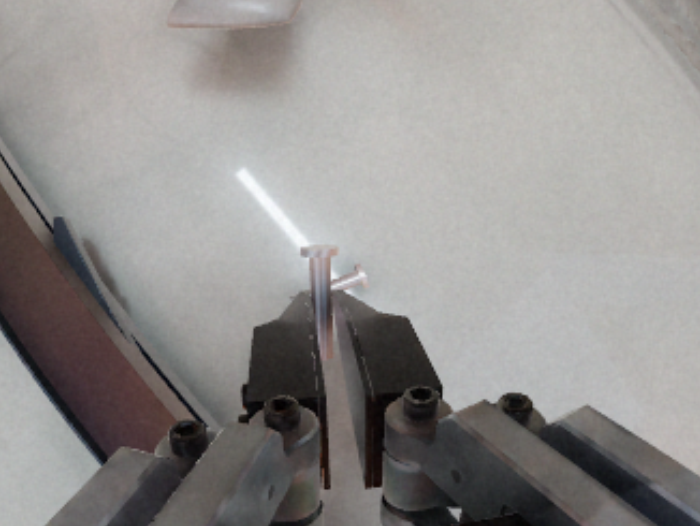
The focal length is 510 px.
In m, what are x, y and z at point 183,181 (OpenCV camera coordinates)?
(-0.067, -0.034, 0.198)

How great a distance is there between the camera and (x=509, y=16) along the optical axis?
0.22 metres

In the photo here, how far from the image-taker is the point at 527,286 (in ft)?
0.69

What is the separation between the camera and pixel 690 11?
0.791 ft

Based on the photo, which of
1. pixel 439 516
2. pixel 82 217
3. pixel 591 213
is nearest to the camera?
pixel 439 516

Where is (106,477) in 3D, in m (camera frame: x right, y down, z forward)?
(-0.025, 0.023, 0.047)

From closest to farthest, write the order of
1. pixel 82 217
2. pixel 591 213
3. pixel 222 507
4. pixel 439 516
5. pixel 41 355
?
pixel 222 507 < pixel 439 516 < pixel 41 355 < pixel 82 217 < pixel 591 213

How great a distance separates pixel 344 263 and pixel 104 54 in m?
0.14

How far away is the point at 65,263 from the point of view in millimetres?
154

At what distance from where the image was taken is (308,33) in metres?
0.21

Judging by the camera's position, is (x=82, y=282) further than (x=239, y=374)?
No

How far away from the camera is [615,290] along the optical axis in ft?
0.71

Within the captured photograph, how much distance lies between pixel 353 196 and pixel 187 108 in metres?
0.08

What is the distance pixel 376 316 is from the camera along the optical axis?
4.09 inches

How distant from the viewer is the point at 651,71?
0.23 m

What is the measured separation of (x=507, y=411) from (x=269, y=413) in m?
0.03

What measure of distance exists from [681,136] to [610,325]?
0.366ft

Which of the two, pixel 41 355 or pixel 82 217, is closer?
pixel 41 355

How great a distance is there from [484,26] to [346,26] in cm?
6.6

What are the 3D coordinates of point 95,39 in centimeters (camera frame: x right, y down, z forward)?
(-11.4, -10.4, 19.9)

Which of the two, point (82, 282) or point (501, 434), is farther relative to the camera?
point (82, 282)

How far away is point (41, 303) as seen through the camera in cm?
14.1

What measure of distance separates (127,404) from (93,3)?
187 mm
